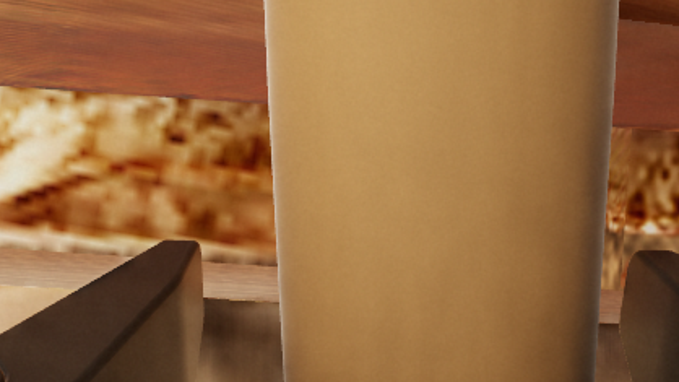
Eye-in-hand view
**Question:** Please estimate how far the surface at 494,104 lies from the surface at 54,309.
A: 30 mm
B: 42 mm
C: 59 mm
**Answer:** B

**Question:** Between the surface at 481,150 and the surface at 39,293, which is nearer the lens?
A: the surface at 39,293
B: the surface at 481,150
**Answer:** B

**Question:** I need to know which of the surface at 609,345 and the surface at 325,264 is farther from the camera.
A: the surface at 325,264
B: the surface at 609,345
**Answer:** B

**Question:** What is the Euclidean distance between the surface at 572,197 and the surface at 481,150?
**Answer:** 10 mm

